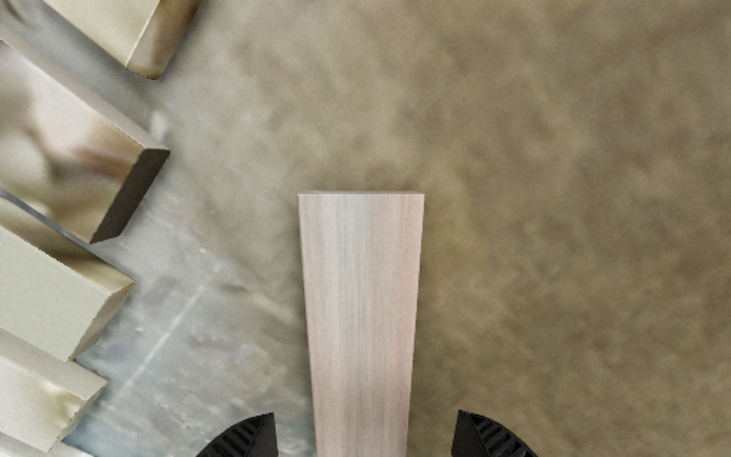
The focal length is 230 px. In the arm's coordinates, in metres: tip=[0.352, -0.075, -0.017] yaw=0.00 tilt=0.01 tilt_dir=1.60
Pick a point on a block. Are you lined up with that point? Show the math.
Block: at (83, 299)
Where the gripper would land: (365, 380)
Offset right in the image ≈ -0.116 m
Offset up in the image ≈ 0.043 m
Image right, in the arm's axes = (cos(yaw), sin(yaw)) = (cos(0.00), sin(0.00)) = (1.000, 0.000)
Image up, in the arm's axes = (-sin(yaw), cos(yaw)) = (0.000, 1.000)
Move = offset right × image right + offset up × image up = -0.116 × (1.000, 0.000) + 0.043 × (0.000, 1.000) = (-0.116, 0.043) m
Goal = tip + move = (0.352, -0.075) + (-0.116, 0.043) = (0.236, -0.032) m
Length of the move = √((-0.116)² + 0.043²) = 0.124 m
Lined up (within 0.02 m)? 0.124 ≥ 0.02, so no
